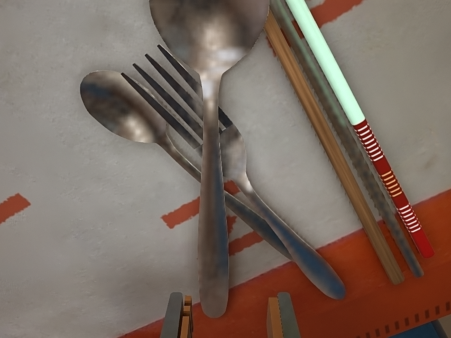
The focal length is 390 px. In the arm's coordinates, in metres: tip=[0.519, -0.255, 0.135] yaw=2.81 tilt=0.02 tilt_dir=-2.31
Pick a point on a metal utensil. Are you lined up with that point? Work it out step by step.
Metal utensil: at (333, 282)
Where the gripper would land: (228, 201)
Error right in the picture ~ 0.057 m
Error up in the picture ~ -0.050 m
Picture right, in the arm's axes = (cos(yaw), sin(yaw)) = (cos(2.81), sin(2.81)) = (-0.946, 0.326)
Picture up, in the arm's axes = (-sin(yaw), cos(yaw)) = (-0.326, -0.946)
Move = error right * picture right + error up * picture up = 0.057 * (-0.946, 0.326) + (-0.050) * (-0.326, -0.946) = (-0.038, 0.066) m
Goal = tip + move = (0.519, -0.255) + (-0.038, 0.066) = (0.481, -0.189) m
Distance to move = sqrt((-0.038)**2 + 0.066**2) = 0.076 m
Lined up (within 0.02 m)? 0.076 >= 0.02, so no
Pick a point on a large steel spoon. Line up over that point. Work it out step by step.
Large steel spoon: at (214, 49)
Where the gripper would land: (228, 201)
Error right in the picture ~ -0.005 m
Error up in the picture ~ 0.073 m
Picture right, in the arm's axes = (cos(yaw), sin(yaw)) = (cos(2.81), sin(2.81)) = (-0.946, 0.326)
Picture up, in the arm's axes = (-sin(yaw), cos(yaw)) = (-0.326, -0.946)
Move = error right * picture right + error up * picture up = -0.005 * (-0.946, 0.326) + 0.073 * (-0.326, -0.946) = (-0.019, -0.071) m
Goal = tip + move = (0.519, -0.255) + (-0.019, -0.071) = (0.500, -0.326) m
Distance to move = sqrt((-0.019)**2 + (-0.071)**2) = 0.073 m
Lined up before moving (within 0.02 m)? 0.073 >= 0.02, so no
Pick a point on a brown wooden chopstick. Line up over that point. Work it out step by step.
Brown wooden chopstick: at (367, 214)
Where the gripper would land: (228, 201)
Error right in the picture ~ 0.066 m
Error up in the picture ~ -0.003 m
Picture right, in the arm's axes = (cos(yaw), sin(yaw)) = (cos(2.81), sin(2.81)) = (-0.946, 0.326)
Picture up, in the arm's axes = (-sin(yaw), cos(yaw)) = (-0.326, -0.946)
Move = error right * picture right + error up * picture up = 0.066 * (-0.946, 0.326) + (-0.003) * (-0.326, -0.946) = (-0.061, 0.024) m
Goal = tip + move = (0.519, -0.255) + (-0.061, 0.024) = (0.458, -0.231) m
Distance to move = sqrt((-0.061)**2 + 0.024**2) = 0.066 m
Lined up before moving (within 0.02 m)? 0.066 >= 0.02, so no
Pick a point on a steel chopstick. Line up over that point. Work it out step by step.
Steel chopstick: at (331, 110)
Where the gripper would land: (228, 201)
Error right in the picture ~ 0.043 m
Error up in the picture ~ 0.049 m
Picture right, in the arm's axes = (cos(yaw), sin(yaw)) = (cos(2.81), sin(2.81)) = (-0.946, 0.326)
Picture up, in the arm's axes = (-sin(yaw), cos(yaw)) = (-0.326, -0.946)
Move = error right * picture right + error up * picture up = 0.043 * (-0.946, 0.326) + 0.049 * (-0.326, -0.946) = (-0.057, -0.032) m
Goal = tip + move = (0.519, -0.255) + (-0.057, -0.032) = (0.462, -0.287) m
Distance to move = sqrt((-0.057)**2 + (-0.032)**2) = 0.065 m
Lined up before moving (within 0.02 m)? 0.065 >= 0.02, so no
